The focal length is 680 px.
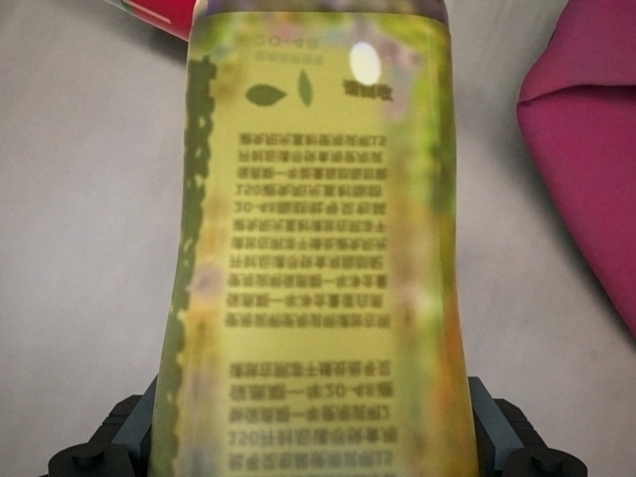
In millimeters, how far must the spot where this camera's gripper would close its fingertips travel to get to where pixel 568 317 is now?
166

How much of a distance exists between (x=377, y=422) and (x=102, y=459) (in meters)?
0.044

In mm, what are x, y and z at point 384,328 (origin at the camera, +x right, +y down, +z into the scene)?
(12, 16, 118)

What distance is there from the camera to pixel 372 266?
122 mm

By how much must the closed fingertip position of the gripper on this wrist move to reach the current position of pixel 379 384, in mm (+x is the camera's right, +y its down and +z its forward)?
(10, -16, -37)

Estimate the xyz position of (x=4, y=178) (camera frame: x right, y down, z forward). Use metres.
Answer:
(-0.137, -0.026, 0.297)

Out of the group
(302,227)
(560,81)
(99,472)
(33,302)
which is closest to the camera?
(99,472)

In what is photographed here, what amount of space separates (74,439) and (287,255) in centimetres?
18.6

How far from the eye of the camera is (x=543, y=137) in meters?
0.265

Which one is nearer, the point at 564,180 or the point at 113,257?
the point at 564,180

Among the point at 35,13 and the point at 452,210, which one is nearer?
the point at 452,210

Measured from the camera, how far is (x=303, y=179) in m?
0.128

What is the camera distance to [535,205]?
0.293m

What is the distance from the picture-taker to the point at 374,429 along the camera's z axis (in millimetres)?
111

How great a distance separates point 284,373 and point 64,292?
19.6 cm

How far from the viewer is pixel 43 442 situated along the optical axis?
0.876 feet

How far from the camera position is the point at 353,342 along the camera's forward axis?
0.117 m

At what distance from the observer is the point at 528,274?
28.5cm

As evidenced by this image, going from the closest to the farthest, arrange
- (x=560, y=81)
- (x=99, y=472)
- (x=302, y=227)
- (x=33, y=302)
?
(x=99, y=472) → (x=302, y=227) → (x=560, y=81) → (x=33, y=302)

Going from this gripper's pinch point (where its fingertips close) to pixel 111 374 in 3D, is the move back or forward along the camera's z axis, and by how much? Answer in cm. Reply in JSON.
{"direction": "forward", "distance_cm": 12.4}

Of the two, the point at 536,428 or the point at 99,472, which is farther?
the point at 536,428

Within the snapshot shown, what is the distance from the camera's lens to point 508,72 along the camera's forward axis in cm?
31.1

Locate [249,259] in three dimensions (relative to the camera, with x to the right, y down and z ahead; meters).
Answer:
(-0.012, 0.004, 0.123)

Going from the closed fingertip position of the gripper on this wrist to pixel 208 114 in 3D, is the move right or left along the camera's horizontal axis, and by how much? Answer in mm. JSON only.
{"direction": "left", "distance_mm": 21}

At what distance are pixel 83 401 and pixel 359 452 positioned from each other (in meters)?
0.193
